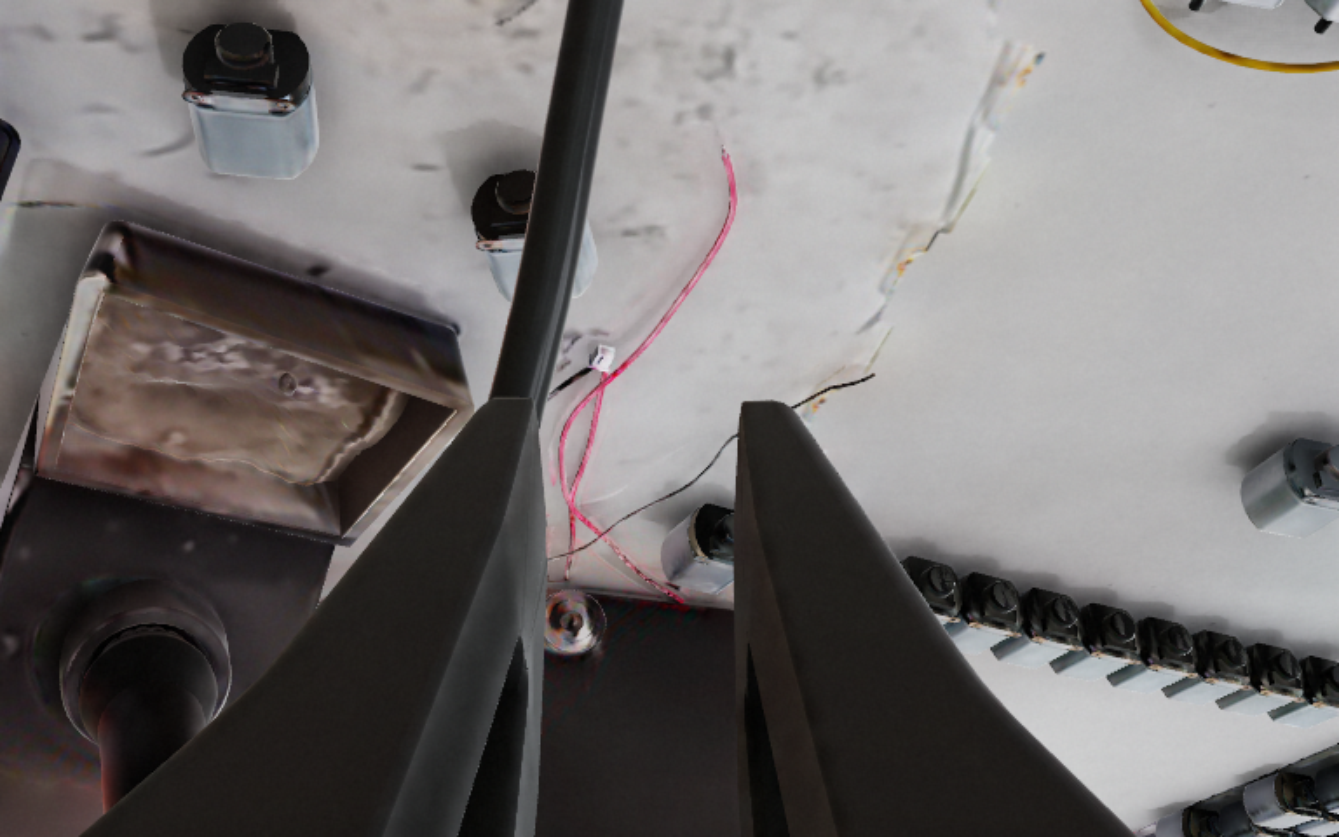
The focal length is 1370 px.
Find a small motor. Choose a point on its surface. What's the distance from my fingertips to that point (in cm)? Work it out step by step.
Where the fingertips would meet: at (639, 467), depth ≈ 9.1 cm
Small motor: at (267, 128), depth ≈ 21.1 cm
Ahead = object depth − fingertip depth = 21.1 − 9.1 = 12.0 cm
Right of the fingertips ≈ -6.0 cm
Down from the fingertips ≈ -4.8 cm
Straight-line distance = √(ahead² + right² + down²) = √(12.0² + (-6.0)² + (-4.8)²) = 14.2 cm
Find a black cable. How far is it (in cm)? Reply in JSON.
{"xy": [555, 208], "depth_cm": 12.4}
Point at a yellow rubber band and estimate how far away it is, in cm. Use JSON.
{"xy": [1198, 47], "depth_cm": 20.9}
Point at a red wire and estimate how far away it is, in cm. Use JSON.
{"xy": [647, 342], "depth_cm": 27.6}
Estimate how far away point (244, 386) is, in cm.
28.4
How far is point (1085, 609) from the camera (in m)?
0.375
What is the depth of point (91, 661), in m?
0.288
